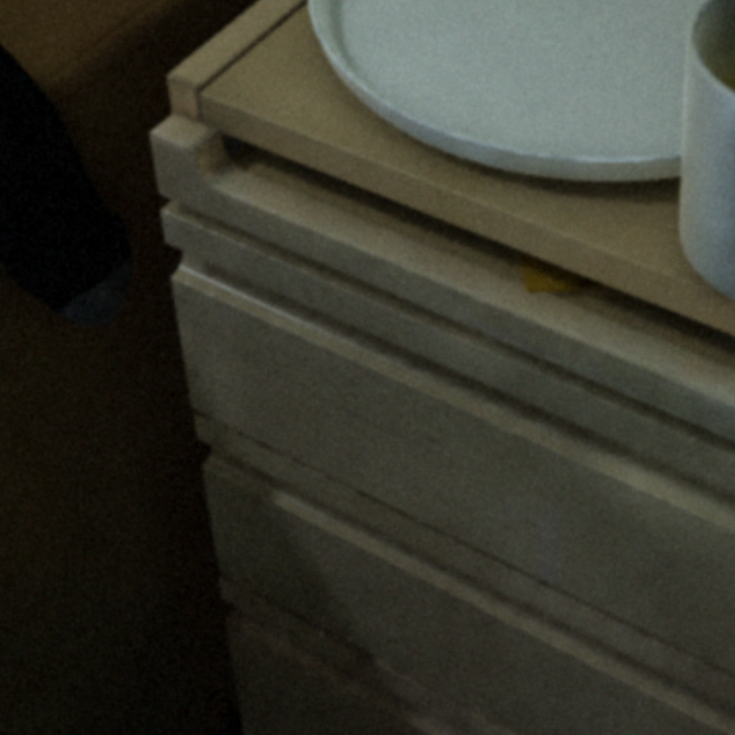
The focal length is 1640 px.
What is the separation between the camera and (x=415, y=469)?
0.785m

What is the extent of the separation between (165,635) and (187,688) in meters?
0.079

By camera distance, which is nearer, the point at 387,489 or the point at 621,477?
the point at 621,477

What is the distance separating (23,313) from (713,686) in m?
0.390

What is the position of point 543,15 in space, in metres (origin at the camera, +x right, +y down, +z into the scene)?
(0.081, -0.162, 0.756)

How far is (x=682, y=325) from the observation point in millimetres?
670

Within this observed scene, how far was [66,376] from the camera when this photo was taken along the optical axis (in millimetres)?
903

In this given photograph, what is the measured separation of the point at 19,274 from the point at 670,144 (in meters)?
0.314

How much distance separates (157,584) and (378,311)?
0.419 m

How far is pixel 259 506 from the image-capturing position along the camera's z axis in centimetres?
89.4

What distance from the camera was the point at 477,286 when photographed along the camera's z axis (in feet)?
2.257

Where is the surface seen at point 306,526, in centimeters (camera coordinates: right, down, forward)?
(-3.2, 8.5, 87.9)

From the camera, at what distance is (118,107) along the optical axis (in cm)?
84.8

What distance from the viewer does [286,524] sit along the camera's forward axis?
35.05 inches

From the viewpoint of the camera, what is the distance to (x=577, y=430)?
71.5 centimetres

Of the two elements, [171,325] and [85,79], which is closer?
[85,79]

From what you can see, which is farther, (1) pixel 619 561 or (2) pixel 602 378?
(1) pixel 619 561

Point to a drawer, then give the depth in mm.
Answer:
(653, 699), 792 mm
